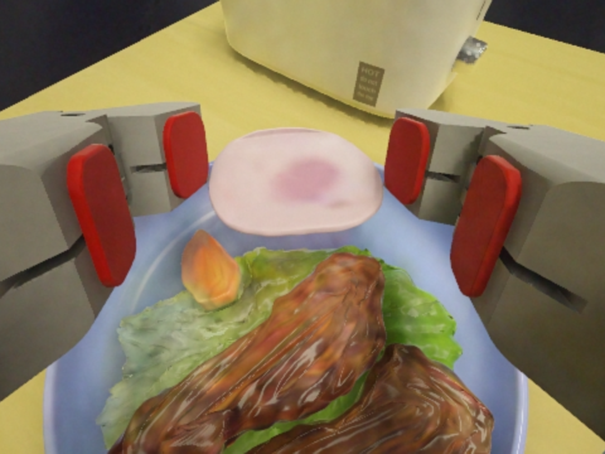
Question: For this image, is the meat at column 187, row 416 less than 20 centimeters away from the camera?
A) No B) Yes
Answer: B

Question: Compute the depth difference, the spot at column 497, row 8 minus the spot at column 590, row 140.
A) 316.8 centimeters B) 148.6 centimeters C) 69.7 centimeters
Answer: C

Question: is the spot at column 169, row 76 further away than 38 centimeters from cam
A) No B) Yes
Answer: A

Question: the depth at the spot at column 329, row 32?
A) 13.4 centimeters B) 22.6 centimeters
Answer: B

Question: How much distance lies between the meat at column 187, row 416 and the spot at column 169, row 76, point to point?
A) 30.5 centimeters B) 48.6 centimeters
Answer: A

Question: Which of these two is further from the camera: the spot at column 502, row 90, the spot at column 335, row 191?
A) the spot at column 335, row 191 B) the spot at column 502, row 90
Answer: B

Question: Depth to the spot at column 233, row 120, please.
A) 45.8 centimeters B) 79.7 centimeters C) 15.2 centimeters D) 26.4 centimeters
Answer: D

